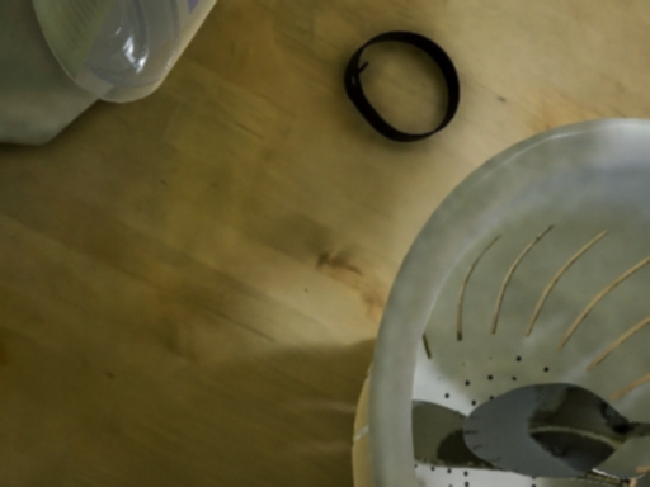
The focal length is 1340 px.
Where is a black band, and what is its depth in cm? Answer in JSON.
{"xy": [356, 97], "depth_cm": 68.3}
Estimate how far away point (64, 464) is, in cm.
59.1
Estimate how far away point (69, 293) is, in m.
0.612
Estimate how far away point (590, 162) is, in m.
0.549
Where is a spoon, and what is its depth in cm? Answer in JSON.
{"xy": [546, 445], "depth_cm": 55.5}
